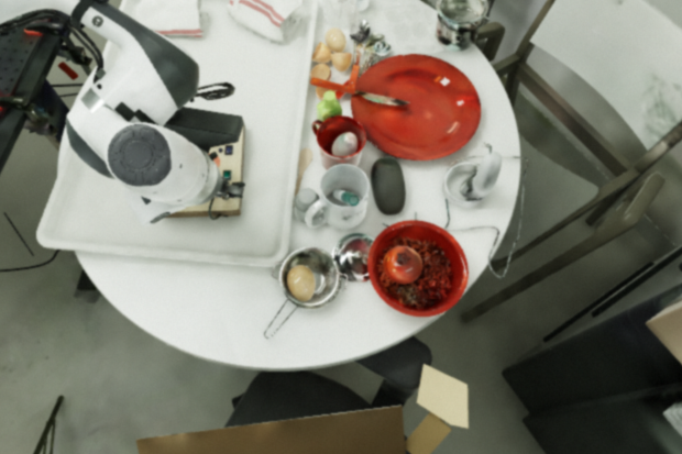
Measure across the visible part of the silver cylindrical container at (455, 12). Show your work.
True span ≈ 10.2 cm
Opposite edges: (436, 9), (488, 9)
Span in pixels = 488 - 436 = 52 px
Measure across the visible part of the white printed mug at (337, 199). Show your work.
True span ≈ 11.9 cm
Opposite edges: (333, 227), (343, 163)
Span in pixels = √((343 - 333)² + (227 - 163)²) = 65 px
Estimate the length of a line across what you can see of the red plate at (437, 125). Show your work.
True span ≈ 25.6 cm
Opposite edges: (351, 107), (480, 107)
Span in pixels = 480 - 351 = 129 px
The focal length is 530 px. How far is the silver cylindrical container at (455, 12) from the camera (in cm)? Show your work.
Depth = focal length × true span / span in pixels = 530 × 10.2 / 52 = 104.0 cm
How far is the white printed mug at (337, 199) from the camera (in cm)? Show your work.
Depth = focal length × true span / span in pixels = 530 × 11.9 / 65 = 97.0 cm
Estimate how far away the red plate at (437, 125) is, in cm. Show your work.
Depth = focal length × true span / span in pixels = 530 × 25.6 / 129 = 105.2 cm
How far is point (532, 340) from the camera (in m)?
1.547
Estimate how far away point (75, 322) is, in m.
1.615
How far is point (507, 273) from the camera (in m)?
1.647
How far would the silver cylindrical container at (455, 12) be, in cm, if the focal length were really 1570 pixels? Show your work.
Depth = focal length × true span / span in pixels = 1570 × 10.2 / 52 = 308.0 cm
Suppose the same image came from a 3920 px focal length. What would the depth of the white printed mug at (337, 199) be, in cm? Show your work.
Depth = focal length × true span / span in pixels = 3920 × 11.9 / 65 = 717.7 cm
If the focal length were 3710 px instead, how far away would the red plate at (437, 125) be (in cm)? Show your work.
Depth = focal length × true span / span in pixels = 3710 × 25.6 / 129 = 736.2 cm
